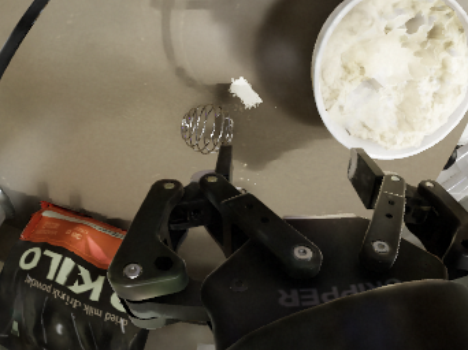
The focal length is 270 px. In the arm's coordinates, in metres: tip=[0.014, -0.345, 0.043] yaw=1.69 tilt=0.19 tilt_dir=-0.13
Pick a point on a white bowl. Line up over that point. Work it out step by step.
White bowl: at (320, 43)
Going straight down, the gripper lands at: (280, 83)
Gap right in the image: about 0.020 m
Gap up in the image: about 0.061 m
Image right, in the arm's axes = (cos(yaw), sin(yaw)) = (cos(1.69), sin(1.69)) = (-0.119, 0.993)
Image up, in the arm's axes = (-sin(yaw), cos(yaw)) = (-0.993, -0.119)
Move = gap right * image right + gap up * image up = 0.020 * (-0.119, 0.993) + 0.061 * (-0.993, -0.119) = (-0.063, 0.013) m
New position = tip + move = (0.014, -0.345) + (-0.063, 0.013) = (-0.049, -0.332) m
Length of the move = sqrt((-0.063)^2 + 0.013^2) = 0.064 m
Lined up before moving (within 0.02 m)? 0.064 >= 0.02, so no
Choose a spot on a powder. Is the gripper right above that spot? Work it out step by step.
Powder: at (418, 30)
Going straight down, the gripper lands at: (280, 83)
Gap right in the image: about 0.106 m
Gap up in the image: about 0.082 m
Image right, in the arm's axes = (cos(yaw), sin(yaw)) = (cos(1.69), sin(1.69)) = (-0.119, 0.993)
Image up, in the arm's axes = (-sin(yaw), cos(yaw)) = (-0.993, -0.119)
Move = gap right * image right + gap up * image up = 0.106 * (-0.119, 0.993) + 0.082 * (-0.993, -0.119) = (-0.094, 0.095) m
New position = tip + move = (0.014, -0.345) + (-0.094, 0.095) = (-0.080, -0.250) m
Length of the move = sqrt((-0.094)^2 + 0.095^2) = 0.134 m
Lined up (within 0.02 m)? 0.134 >= 0.02, so no
